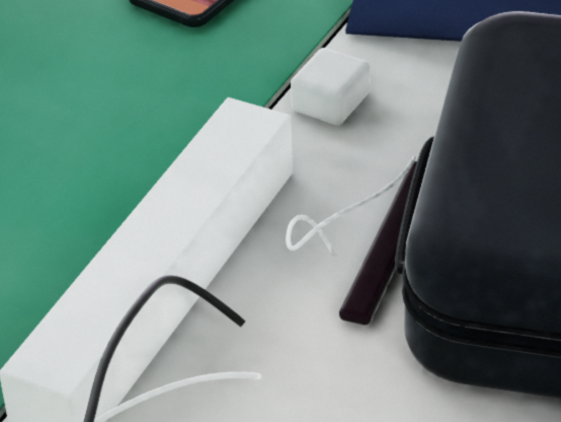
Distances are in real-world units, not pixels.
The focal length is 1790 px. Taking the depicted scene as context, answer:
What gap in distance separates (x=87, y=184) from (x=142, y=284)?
0.157 meters

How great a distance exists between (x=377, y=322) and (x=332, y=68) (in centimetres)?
21.7

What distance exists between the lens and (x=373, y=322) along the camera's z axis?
3.497 feet

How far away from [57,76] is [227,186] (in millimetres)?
219

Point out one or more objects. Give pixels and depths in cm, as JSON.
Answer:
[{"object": "charger", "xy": [326, 89], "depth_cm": 119.2}]

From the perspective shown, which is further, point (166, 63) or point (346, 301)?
point (166, 63)

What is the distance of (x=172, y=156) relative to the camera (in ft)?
3.876

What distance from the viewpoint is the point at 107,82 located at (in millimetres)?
1244

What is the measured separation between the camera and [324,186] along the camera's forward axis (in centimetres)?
116.1

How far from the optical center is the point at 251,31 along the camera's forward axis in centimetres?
128.5

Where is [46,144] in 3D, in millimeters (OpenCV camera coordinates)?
(-156, -44, 1195)

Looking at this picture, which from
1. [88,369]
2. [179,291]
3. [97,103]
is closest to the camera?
[88,369]

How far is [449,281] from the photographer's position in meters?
0.970

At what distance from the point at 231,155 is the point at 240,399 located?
0.166 m

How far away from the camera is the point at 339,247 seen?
3.663 ft

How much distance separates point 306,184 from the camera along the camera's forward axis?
3.815 ft

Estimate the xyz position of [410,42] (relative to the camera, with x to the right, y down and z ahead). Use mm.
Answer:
(93, -120, 1277)

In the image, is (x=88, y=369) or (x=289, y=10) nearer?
(x=88, y=369)
